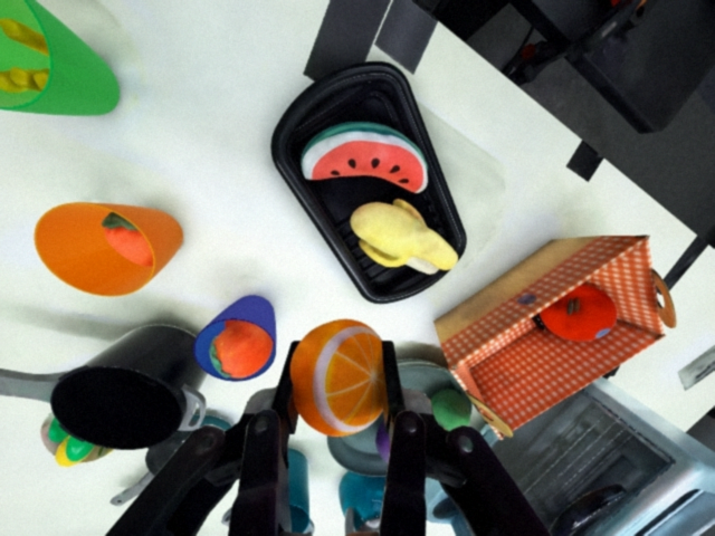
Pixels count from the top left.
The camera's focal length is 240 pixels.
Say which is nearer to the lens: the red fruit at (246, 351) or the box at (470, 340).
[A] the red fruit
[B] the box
A
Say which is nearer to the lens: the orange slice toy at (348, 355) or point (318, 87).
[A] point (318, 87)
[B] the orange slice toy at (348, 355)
B
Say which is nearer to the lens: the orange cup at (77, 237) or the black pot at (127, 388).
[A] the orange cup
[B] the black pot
A
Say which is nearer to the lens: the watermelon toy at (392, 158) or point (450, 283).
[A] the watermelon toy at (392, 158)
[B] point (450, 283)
A
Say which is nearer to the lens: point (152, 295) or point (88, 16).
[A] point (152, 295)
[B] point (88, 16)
B
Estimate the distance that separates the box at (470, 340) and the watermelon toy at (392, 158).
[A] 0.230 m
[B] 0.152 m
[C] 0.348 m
A
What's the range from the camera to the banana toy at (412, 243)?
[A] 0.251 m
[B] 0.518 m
A
